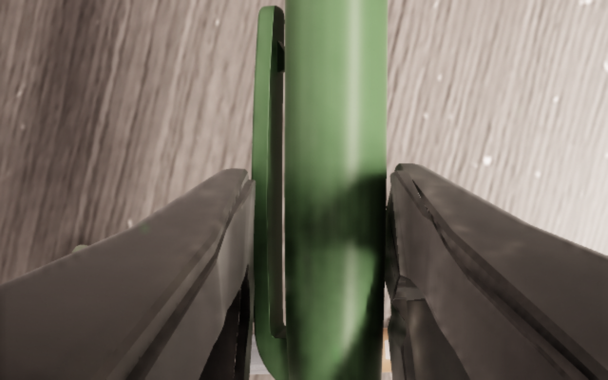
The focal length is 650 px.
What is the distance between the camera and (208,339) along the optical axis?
5.0 centimetres

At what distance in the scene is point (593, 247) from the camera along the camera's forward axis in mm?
180

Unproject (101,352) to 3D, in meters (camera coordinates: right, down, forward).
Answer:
(-0.010, 0.008, 0.032)

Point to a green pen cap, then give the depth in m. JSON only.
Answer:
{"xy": [346, 156], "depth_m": 0.079}

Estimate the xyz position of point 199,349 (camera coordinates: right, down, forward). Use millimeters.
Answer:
(-7, 11, 47)

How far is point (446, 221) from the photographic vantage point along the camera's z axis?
2.20 inches

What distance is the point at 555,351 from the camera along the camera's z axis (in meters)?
0.034

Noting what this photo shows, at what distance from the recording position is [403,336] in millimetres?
75

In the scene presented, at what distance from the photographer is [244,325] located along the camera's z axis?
0.257ft

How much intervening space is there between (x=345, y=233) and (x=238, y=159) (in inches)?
4.06

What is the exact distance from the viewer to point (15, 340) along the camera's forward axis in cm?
3.3

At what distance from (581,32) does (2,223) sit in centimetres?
16.6

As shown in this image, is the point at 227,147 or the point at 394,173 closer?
the point at 394,173

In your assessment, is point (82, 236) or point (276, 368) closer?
point (276, 368)

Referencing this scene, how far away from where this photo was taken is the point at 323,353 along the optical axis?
81mm

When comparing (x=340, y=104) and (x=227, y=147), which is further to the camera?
(x=227, y=147)

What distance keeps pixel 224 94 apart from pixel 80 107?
4.0 cm

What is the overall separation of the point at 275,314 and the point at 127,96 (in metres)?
0.108
